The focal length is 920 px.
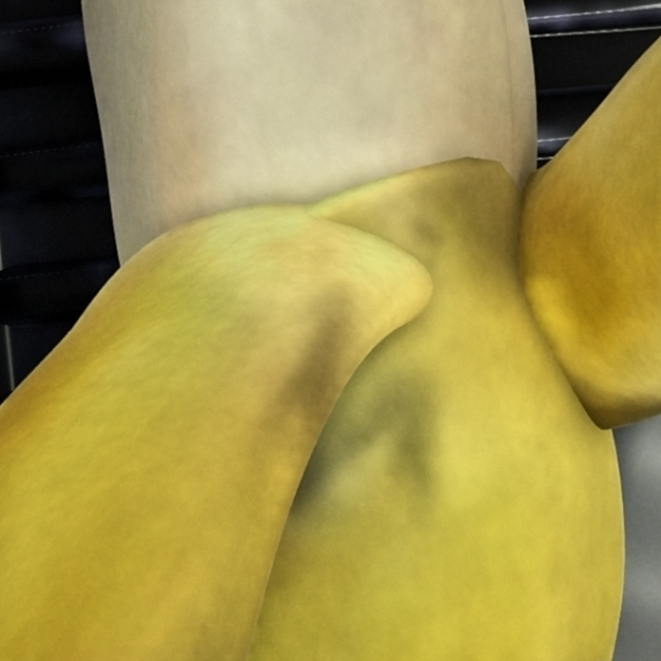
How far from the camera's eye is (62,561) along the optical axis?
0.052 meters

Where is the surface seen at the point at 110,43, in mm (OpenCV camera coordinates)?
(-21, -28, 90)

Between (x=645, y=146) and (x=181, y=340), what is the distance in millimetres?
35

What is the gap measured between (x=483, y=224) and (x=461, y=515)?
0.079ft

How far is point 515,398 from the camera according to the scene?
0.246ft

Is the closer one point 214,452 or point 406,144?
point 214,452

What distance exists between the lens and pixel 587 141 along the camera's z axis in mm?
74

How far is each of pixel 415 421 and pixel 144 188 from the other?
0.034 m

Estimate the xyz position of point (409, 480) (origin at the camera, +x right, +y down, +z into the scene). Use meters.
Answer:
(0.006, 0.012, 0.073)

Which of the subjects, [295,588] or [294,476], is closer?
[294,476]

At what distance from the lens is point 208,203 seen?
0.259 feet

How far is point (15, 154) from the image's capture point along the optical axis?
0.133 meters

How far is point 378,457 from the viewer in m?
0.074

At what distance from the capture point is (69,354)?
0.067 m

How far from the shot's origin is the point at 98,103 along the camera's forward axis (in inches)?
3.94

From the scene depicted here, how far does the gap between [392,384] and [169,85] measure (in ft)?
0.104

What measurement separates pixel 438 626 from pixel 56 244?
0.283 feet

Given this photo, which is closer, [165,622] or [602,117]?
[165,622]

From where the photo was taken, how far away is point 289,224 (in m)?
0.071

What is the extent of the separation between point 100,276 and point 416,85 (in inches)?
2.78

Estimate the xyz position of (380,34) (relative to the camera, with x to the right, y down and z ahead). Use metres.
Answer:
(0.004, -0.024, 0.074)
